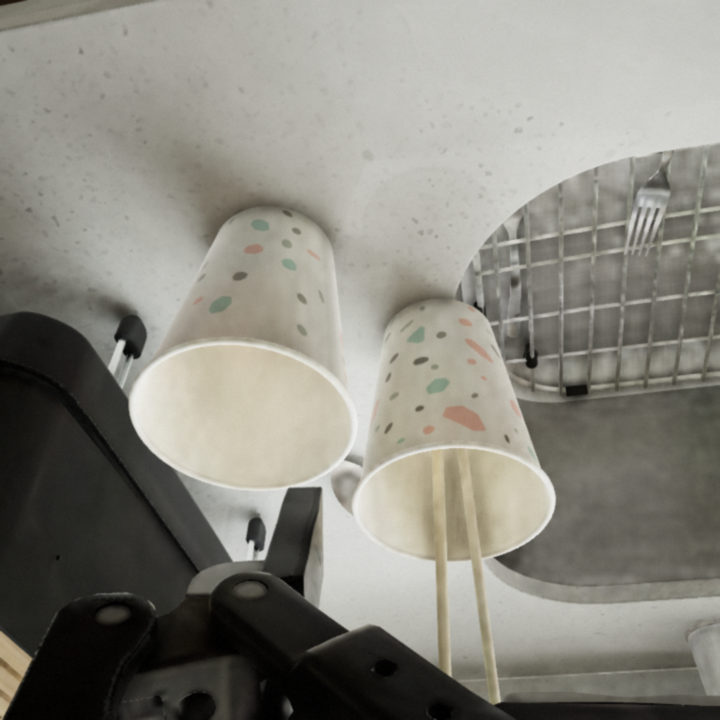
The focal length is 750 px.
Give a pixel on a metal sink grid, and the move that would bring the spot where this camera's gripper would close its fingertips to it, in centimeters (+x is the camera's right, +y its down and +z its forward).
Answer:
(479, 305), offset (7.1, -8.2, 49.5)

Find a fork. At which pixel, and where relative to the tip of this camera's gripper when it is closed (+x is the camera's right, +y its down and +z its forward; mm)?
(652, 187), offset (193, -167, 414)

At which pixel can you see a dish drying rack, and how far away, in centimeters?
[165, 493], 38.4 centimeters

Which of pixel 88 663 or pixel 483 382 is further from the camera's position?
pixel 483 382

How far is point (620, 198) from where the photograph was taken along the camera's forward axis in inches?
24.38

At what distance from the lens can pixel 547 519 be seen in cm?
33.2

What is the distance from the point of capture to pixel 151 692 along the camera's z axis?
102 millimetres

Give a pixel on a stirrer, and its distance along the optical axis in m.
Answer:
[495,694], 0.335 m

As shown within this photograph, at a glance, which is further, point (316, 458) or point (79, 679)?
point (316, 458)

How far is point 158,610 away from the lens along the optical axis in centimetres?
35.9

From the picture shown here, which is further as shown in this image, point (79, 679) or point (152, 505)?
point (152, 505)

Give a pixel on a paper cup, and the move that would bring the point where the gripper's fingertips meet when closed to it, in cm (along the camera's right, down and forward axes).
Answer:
(276, 403), offset (-7.4, -1.3, 18.2)

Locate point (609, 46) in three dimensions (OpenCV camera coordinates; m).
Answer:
(0.100, -0.125, 0.299)

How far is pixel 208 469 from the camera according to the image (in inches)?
12.65

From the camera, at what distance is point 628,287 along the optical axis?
0.683 meters

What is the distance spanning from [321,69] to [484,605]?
0.246m

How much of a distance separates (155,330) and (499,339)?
397 millimetres

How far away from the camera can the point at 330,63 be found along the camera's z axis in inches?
12.04

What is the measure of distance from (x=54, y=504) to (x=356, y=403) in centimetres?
19.4

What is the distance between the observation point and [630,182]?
579mm

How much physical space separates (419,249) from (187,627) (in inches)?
11.03

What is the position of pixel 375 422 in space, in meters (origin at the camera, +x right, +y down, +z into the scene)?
(0.007, 0.028, 0.342)
